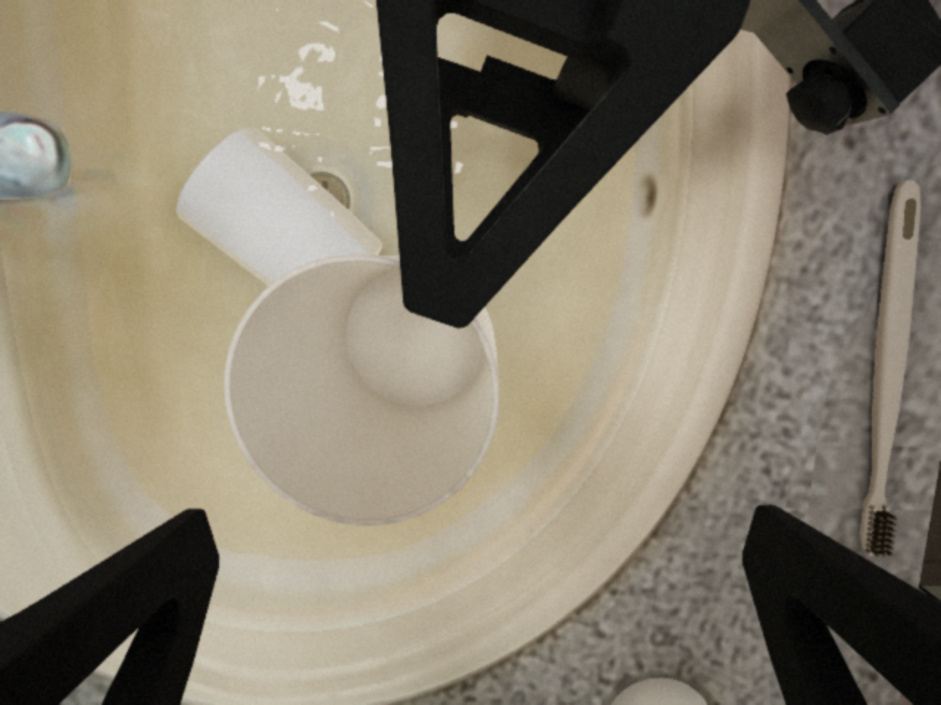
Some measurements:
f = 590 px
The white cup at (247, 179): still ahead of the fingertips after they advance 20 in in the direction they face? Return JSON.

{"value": false}

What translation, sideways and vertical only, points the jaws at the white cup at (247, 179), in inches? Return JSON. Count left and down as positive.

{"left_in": 4.5, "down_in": -0.5}

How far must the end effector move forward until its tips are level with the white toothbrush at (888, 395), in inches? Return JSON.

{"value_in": 6.2}

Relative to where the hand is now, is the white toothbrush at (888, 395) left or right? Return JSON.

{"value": "right"}

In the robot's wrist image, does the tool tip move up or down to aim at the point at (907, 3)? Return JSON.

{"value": "up"}

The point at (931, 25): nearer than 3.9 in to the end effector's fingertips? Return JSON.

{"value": false}

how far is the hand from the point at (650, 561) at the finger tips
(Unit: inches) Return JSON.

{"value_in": 9.0}

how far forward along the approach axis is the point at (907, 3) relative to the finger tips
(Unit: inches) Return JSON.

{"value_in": 3.8}

